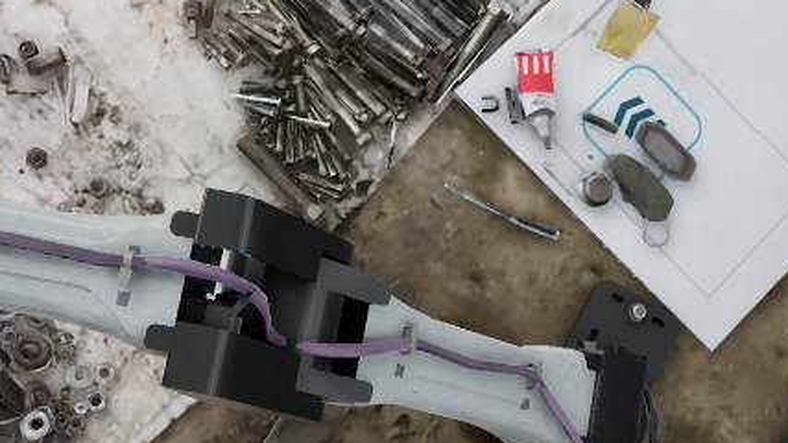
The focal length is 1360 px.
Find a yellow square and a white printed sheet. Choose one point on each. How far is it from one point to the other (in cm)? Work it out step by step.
Yellow square: pixel (628, 34), depth: about 102.8 cm
White printed sheet: pixel (785, 117), depth: about 104.0 cm
Gap across the image: about 13.7 cm
Depth gap = 104.0 - 102.8 = 1.2 cm
Distance = sqrt(gap across the image^2 + depth gap^2) = sqrt(13.7^2 + 1.2^2) = 13.8 cm
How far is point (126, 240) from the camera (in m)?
0.61
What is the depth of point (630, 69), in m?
1.03
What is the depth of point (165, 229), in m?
0.61
